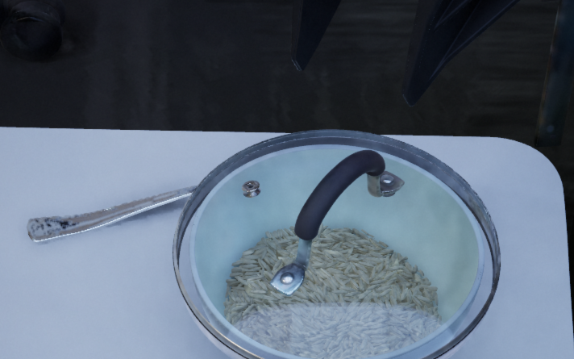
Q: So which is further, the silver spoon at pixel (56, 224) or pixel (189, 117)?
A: pixel (189, 117)
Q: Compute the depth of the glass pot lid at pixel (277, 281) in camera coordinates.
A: approximately 1.09m
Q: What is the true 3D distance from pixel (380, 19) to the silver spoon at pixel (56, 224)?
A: approximately 1.08m
